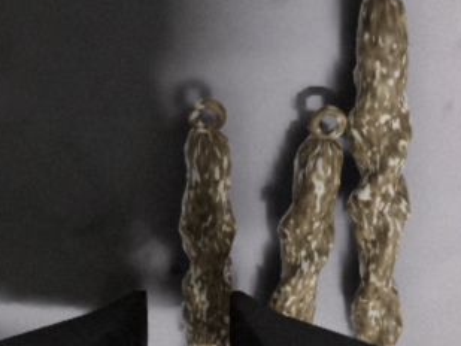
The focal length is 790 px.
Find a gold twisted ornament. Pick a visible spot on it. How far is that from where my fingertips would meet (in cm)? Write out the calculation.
Where the fingertips would meet: pixel (188, 316), depth ≈ 17.8 cm
Gold twisted ornament: pixel (214, 245), depth ≈ 16.1 cm
Ahead = object depth − fingertip depth = 16.1 − 17.8 = -1.7 cm
Right of the fingertips ≈ 0.6 cm
Down from the fingertips ≈ -1.7 cm
Straight-line distance = √(ahead² + right² + down²) = √((-1.7)² + 0.6² + (-1.7)²) = 2.5 cm
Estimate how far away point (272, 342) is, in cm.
11.3
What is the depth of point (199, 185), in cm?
14.9
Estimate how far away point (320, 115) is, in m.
0.145
